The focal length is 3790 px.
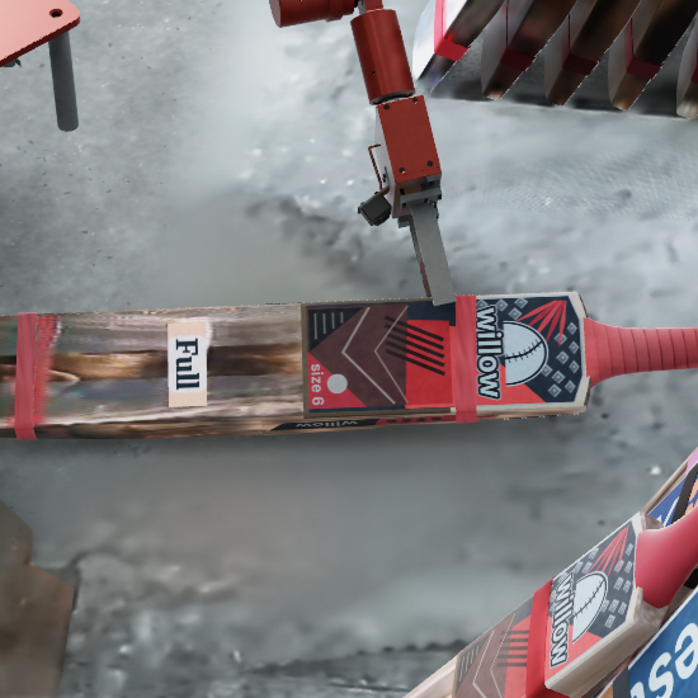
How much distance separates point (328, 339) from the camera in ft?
11.214

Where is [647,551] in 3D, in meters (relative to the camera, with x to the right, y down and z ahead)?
(0.212, 0.144, 2.697)

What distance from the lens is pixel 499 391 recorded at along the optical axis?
11.134ft

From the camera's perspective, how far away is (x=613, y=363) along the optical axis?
3399mm

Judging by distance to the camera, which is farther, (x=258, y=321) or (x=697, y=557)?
(x=258, y=321)

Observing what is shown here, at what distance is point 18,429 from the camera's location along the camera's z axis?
11.148 ft

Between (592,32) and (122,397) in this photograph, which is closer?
(122,397)

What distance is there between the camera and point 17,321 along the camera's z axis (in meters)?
3.437

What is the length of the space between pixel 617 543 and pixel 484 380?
2.187ft

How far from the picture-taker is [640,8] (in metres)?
3.680

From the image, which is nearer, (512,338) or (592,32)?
(512,338)

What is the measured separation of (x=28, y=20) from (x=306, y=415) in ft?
1.434

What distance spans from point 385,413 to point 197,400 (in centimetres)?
16.9

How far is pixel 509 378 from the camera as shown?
3398 millimetres

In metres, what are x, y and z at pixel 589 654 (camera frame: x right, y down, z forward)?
(0.171, 0.217, 2.704)

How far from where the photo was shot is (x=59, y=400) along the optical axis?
340.5 centimetres

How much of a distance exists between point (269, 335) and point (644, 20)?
0.522 meters
